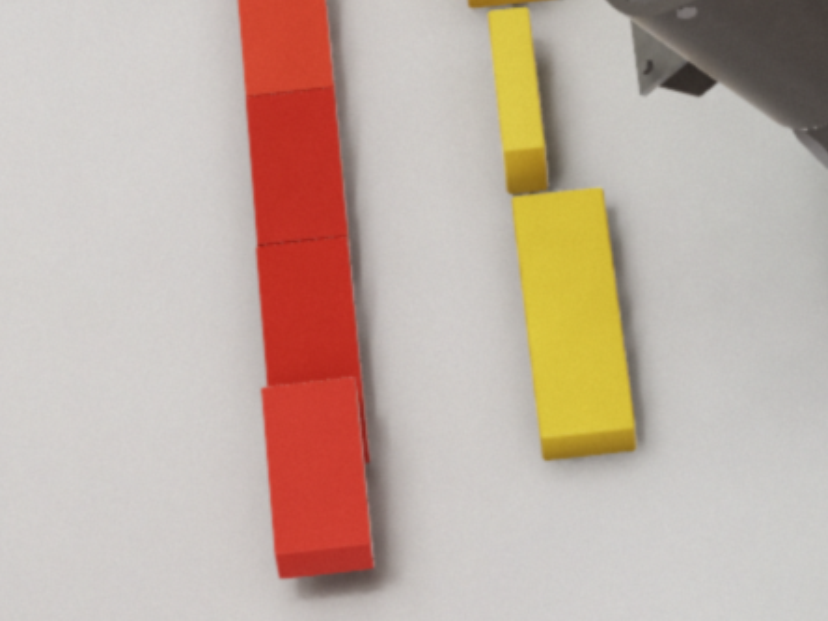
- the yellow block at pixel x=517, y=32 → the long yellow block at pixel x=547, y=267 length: 0.08m
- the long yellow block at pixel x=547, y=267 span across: 0.03m
